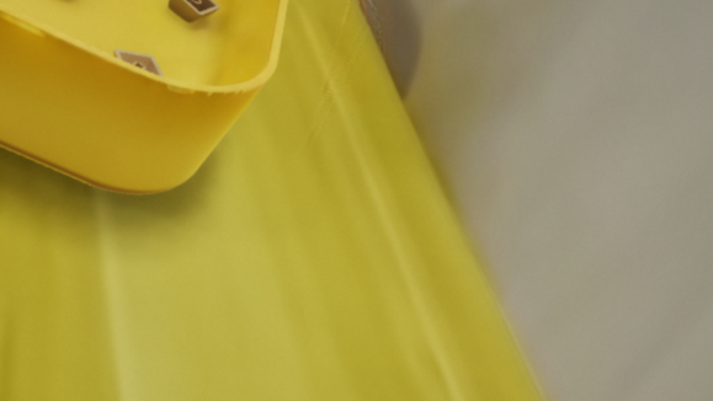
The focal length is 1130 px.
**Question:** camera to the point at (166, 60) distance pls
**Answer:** 47.6 centimetres

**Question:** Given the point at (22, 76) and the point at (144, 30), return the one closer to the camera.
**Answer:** the point at (22, 76)

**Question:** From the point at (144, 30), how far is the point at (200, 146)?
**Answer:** 11.6 centimetres

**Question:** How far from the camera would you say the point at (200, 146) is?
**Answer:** 39.1 centimetres

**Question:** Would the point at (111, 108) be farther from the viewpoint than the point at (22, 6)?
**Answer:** no

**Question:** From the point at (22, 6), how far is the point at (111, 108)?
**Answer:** 11.7 centimetres

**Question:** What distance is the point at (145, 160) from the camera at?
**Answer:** 38.2 centimetres

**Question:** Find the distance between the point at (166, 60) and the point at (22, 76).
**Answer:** 12.5 centimetres

